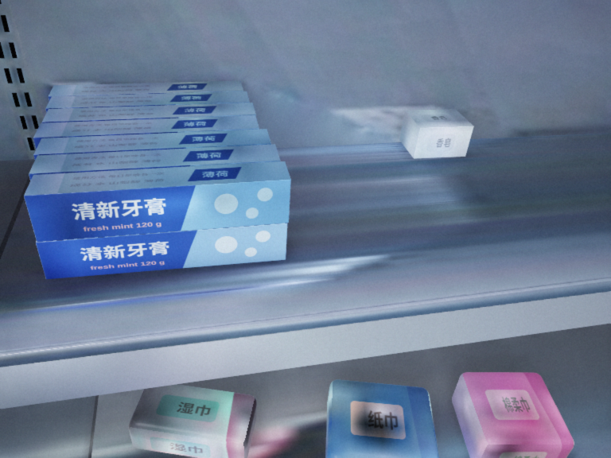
Question: how far between the white box located at column 418, row 139 and the toothpaste box located at column 160, row 88
[centimeters]
Answer: It's about 29.0 cm.

Question: Along the optical axis, what's the offset from the toothpaste box located at column 160, row 88 to the spot at pixel column 507, row 440 (centimeters)?
Answer: by 12.8 cm

Question: From where the camera sits, does the spot at pixel column 154, row 233 lie nearer than the white box located at column 418, row 139? True or false?
Answer: True.

Question: how far between the spot at pixel column 224, row 147 and the spot at pixel column 149, row 203
[centimeters]
Answer: About 8.5 cm.

Question: Please tell me whether the spot at pixel column 99, row 267 or the spot at pixel column 532, row 405 is farther from the camera.
Answer: The spot at pixel column 532, row 405 lies farther out.

Question: Need the closer of the spot at pixel column 224, row 147 and the spot at pixel column 340, row 421 to the camera.
Answer: It looks like the spot at pixel column 224, row 147 is nearer.

Question: distance from camera to the spot at pixel column 149, row 203 (centimeters)?
Answer: About 37.8 cm from the camera.

